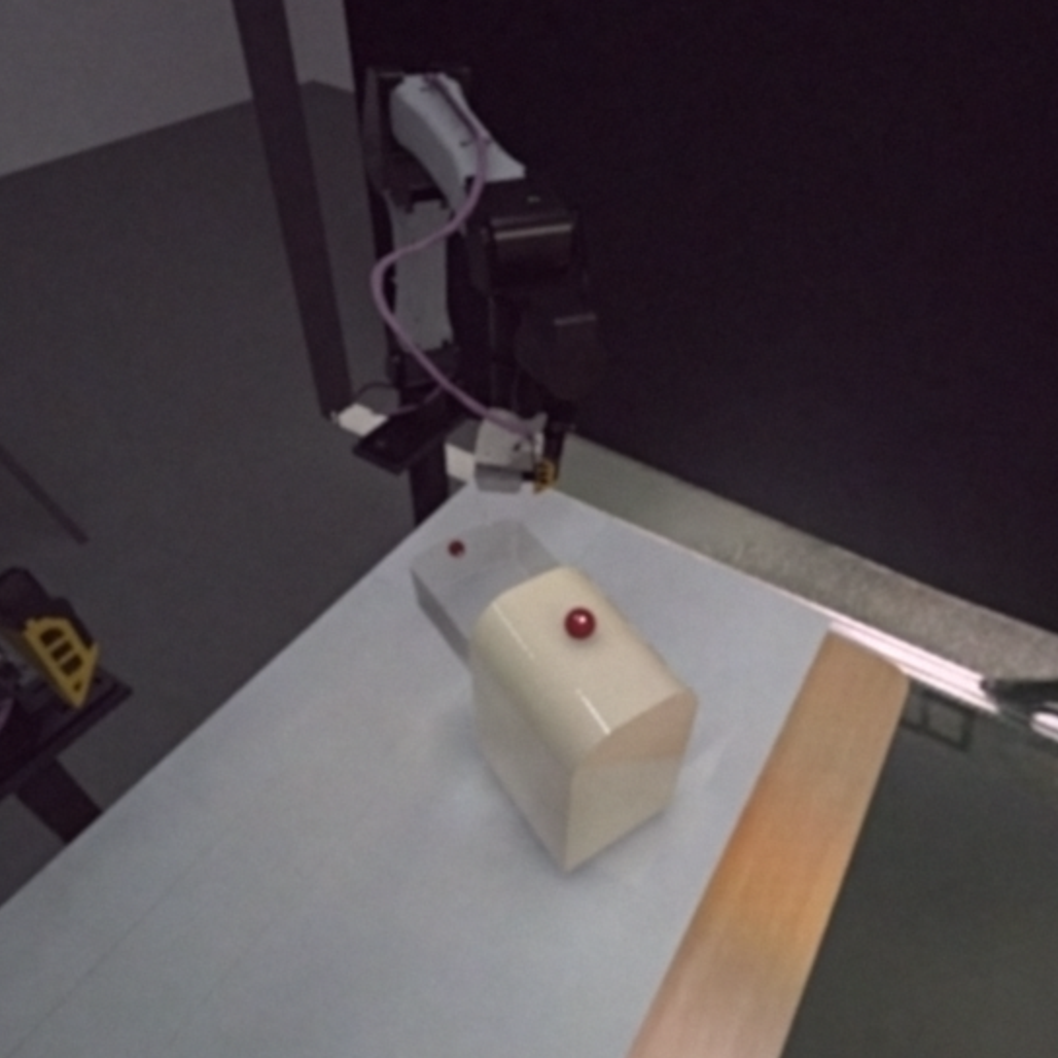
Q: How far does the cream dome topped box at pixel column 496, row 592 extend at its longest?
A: It's 0.321 meters long.
